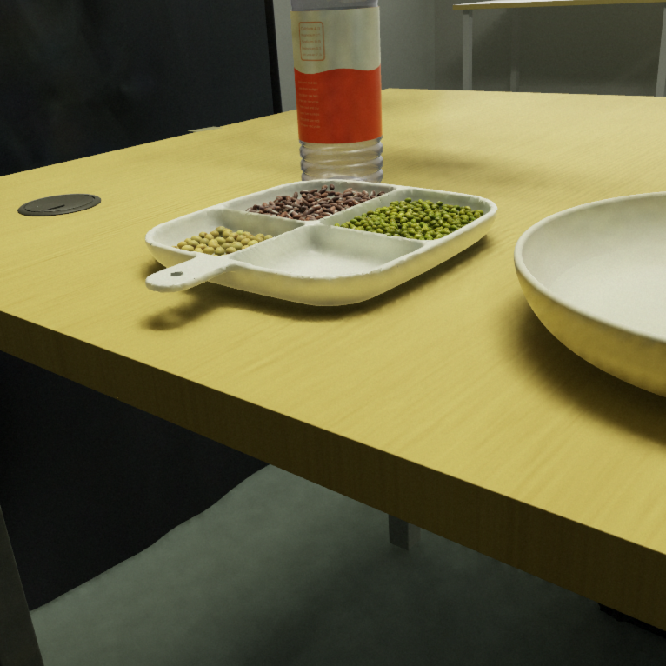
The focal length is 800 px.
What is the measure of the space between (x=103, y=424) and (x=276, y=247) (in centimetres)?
91.2

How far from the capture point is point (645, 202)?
40.7 centimetres

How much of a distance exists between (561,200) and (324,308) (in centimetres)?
23.0

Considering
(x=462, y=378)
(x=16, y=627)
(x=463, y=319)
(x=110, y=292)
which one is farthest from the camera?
(x=16, y=627)

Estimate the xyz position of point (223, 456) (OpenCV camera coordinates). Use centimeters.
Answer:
(-20.2, 22.8, 147.8)

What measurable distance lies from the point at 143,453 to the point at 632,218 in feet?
3.474

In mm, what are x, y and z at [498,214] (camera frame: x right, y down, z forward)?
(106, -76, 509)

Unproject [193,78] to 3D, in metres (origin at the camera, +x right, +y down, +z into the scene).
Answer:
(-0.218, -0.398, 1.247)

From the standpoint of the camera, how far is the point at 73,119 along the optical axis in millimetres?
1089

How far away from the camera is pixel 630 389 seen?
288 millimetres

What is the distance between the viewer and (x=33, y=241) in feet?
1.698

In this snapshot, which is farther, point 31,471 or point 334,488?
point 31,471

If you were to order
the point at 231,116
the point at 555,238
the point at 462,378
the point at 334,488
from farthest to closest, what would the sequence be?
the point at 231,116 > the point at 555,238 > the point at 462,378 > the point at 334,488

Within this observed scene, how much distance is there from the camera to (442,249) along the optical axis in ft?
1.317

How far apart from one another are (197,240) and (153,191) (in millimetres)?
180

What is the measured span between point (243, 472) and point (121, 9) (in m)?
0.845

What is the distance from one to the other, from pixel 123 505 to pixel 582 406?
1.152 meters

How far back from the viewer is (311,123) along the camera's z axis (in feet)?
1.838

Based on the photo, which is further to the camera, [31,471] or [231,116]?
[231,116]

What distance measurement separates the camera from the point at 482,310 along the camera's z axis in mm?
364

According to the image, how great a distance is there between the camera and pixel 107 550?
4.315ft

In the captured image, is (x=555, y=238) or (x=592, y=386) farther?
(x=555, y=238)

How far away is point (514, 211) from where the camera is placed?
1.681 feet
